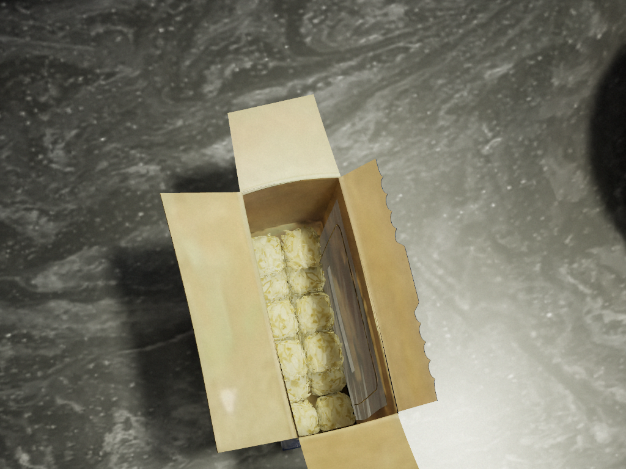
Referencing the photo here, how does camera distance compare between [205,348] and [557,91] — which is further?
[557,91]

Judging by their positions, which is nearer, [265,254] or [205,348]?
[205,348]

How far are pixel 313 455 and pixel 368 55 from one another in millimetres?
269

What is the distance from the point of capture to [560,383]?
0.61m

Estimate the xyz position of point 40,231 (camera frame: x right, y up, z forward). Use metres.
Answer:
(-0.148, 0.001, 0.612)

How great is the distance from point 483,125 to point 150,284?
0.682 ft

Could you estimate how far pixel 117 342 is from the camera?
60.2 centimetres

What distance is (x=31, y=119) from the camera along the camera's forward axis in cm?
62.6

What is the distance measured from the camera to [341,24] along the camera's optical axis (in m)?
0.65

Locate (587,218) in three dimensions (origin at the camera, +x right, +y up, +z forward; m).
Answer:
(0.154, 0.009, 0.636)

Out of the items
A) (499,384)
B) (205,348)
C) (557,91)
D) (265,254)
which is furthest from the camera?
(557,91)

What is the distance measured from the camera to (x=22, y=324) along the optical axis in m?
0.60

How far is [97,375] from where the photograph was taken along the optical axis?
23.51 inches

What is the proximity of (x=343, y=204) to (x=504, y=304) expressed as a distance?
0.521 ft

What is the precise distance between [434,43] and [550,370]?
7.76 inches

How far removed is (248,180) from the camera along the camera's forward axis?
0.49m

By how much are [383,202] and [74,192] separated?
209 millimetres

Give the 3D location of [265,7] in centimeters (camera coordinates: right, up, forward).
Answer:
(-2.8, 13.0, 65.0)

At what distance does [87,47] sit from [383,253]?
24.7 centimetres

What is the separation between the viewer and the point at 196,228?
1.547 ft

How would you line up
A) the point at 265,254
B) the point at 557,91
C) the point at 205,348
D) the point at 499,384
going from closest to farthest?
the point at 205,348 → the point at 265,254 → the point at 499,384 → the point at 557,91

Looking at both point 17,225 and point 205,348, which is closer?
point 205,348

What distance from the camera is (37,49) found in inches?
25.01
